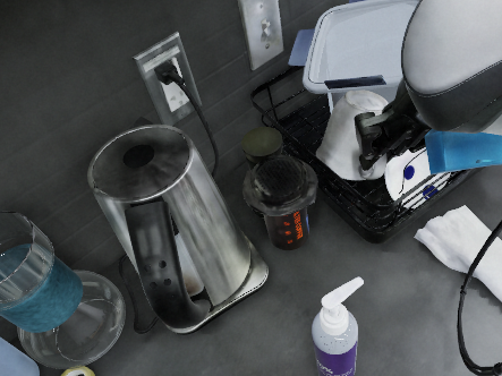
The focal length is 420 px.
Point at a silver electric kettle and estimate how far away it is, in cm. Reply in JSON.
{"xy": [141, 190], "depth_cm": 42.2}
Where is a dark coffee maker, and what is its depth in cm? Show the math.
Location: (286, 205)
Opposite edges: (263, 214), (318, 180)
Size in the image = √((318 - 263)² + (214 - 180)²) = 65 px
Physical size ≈ 8.8 cm
Depth = focal length × physical size / size in the image = 420 × 8.8 / 65 = 56.9 cm
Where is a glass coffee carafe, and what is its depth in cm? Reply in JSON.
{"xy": [81, 304], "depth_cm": 52.2}
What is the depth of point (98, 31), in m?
0.460
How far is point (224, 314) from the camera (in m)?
0.599
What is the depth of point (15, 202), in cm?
50.2
